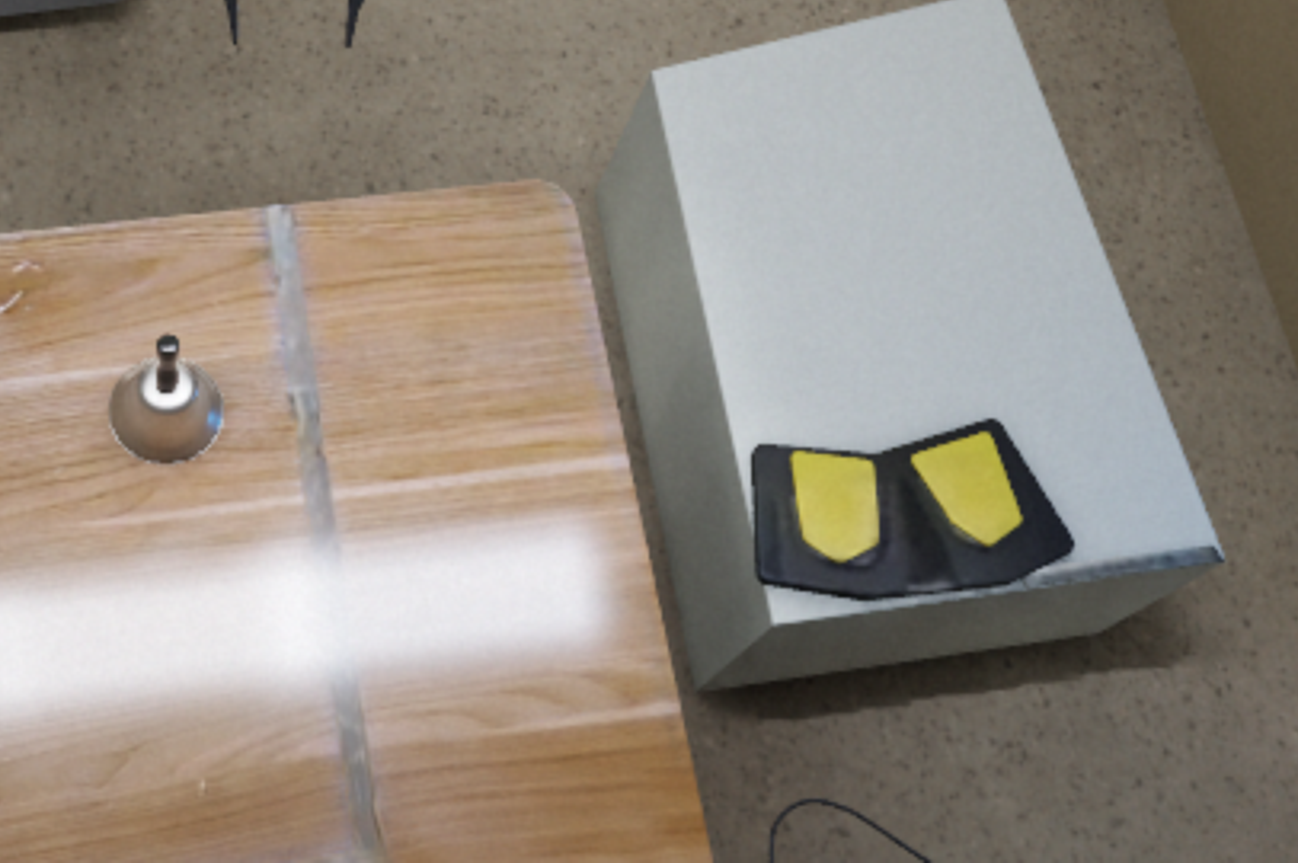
d(the pale grey box at <816, 231>, the handbell at <151, 407>) = 1.01 m
the handbell width (real) = 0.08 m
the pale grey box - width = 0.54 m
nearer item, the pale grey box vs the handbell = The handbell
